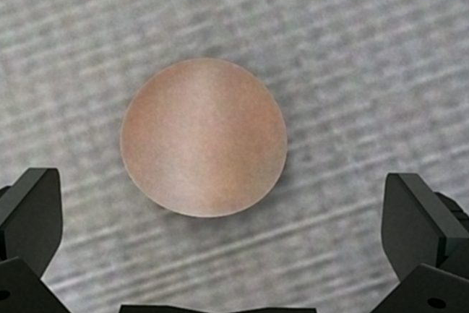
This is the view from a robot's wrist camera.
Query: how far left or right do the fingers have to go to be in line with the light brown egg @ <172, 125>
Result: 0.017m left
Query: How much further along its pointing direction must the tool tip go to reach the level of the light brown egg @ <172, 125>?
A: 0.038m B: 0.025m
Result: A: 0.038m
